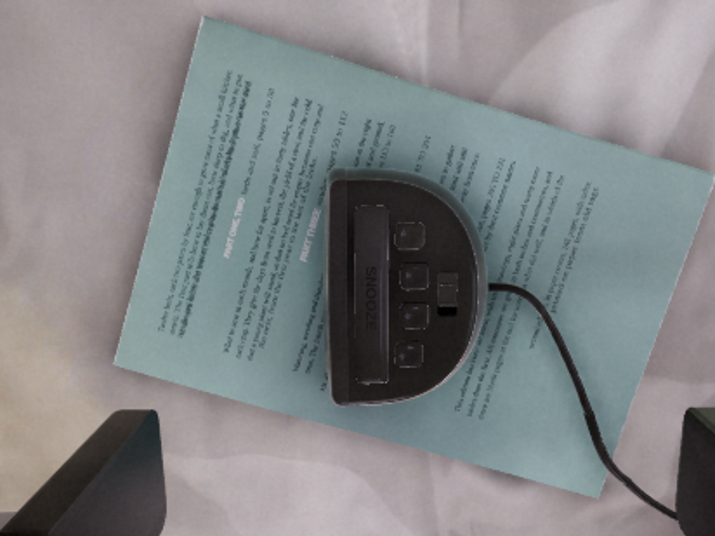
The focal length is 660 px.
Operator: how far do I still have to push forward to be even with the black alarm clock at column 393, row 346
Use a full sentence.
Robot: In the pointing direction, the distance still to close between the jaws and the black alarm clock is 5.2in.
Operator: need to line the fingers up with the surface at column 292, row 307, which way, left or right? Use a full sentence.
Robot: In the photo, the surface at column 292, row 307 is found to the left of the gripper.
Operator: The surface at column 629, row 14 — how much sideways and how much up or down to line up? Use a full sentence.
Robot: To center the surface at column 629, row 14 on the tool axis, the gripper moves 4.2in right and 4.2in up.
Operator: What's the sideways correction so the jaws line up with the black alarm clock? Use a full sentence.
Robot: In the left-right direction, the black alarm clock is displaced from the claw by 0.1in left.
Operator: Measured only along the gripper's pointing direction, how far away from the fingertips is the surface at column 629, row 14? Use a full sentence.
Robot: The forward offset of the surface at column 629, row 14 from the gripper's fingertips along the gripper's pointing direction is 8.1in.
